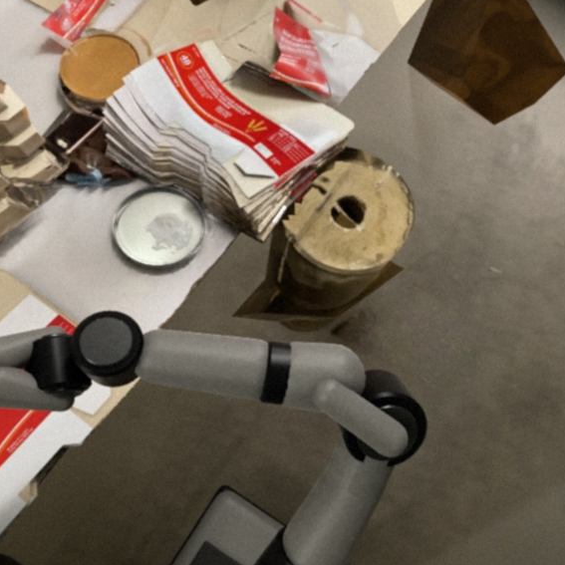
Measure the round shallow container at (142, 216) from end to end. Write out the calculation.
Physical size ≈ 14.8 cm
Edges: (111, 226), (205, 226)
Apparent size = 205 - 111 = 94 px
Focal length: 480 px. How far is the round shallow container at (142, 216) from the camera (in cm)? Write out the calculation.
Distance from the camera = focal length × physical size / apparent size = 480 × 14.8 / 94 = 75.6 cm
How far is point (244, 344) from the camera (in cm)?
46.9
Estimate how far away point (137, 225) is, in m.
0.787
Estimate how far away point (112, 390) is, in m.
0.686
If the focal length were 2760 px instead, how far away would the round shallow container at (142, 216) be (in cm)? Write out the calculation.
Distance from the camera = focal length × physical size / apparent size = 2760 × 14.8 / 94 = 434.6 cm
